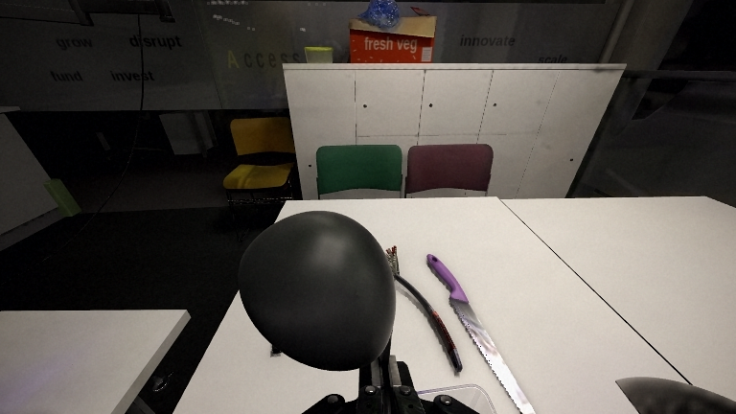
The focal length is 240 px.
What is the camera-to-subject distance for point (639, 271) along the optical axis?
55.9 centimetres

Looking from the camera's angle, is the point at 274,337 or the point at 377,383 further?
the point at 377,383

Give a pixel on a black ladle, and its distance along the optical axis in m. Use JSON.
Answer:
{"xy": [333, 298], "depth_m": 0.094}

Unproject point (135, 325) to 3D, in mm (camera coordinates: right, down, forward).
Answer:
(-414, 211, 432)

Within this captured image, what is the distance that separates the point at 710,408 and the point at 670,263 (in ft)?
2.590

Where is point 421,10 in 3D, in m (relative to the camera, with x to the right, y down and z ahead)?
(0.314, -1.161, 1.431)

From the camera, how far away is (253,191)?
1.608 metres

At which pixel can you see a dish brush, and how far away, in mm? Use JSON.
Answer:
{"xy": [452, 354], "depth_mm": 386}

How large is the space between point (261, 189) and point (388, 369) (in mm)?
1655

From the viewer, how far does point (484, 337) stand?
41.8 centimetres

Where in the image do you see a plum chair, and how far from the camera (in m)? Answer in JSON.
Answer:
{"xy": [477, 161], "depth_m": 1.332}

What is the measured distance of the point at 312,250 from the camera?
0.333 feet

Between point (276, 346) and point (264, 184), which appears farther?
point (264, 184)

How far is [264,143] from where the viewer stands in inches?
73.09

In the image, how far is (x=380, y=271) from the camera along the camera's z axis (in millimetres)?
115

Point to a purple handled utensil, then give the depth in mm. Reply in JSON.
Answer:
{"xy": [478, 329], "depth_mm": 431}

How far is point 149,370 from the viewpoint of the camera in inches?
15.02

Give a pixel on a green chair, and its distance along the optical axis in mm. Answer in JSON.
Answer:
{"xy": [375, 161], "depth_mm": 1354}

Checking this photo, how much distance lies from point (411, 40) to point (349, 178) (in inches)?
34.73

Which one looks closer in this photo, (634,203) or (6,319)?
(6,319)

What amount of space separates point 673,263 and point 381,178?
1.091m

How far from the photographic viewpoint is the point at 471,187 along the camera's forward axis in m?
1.408
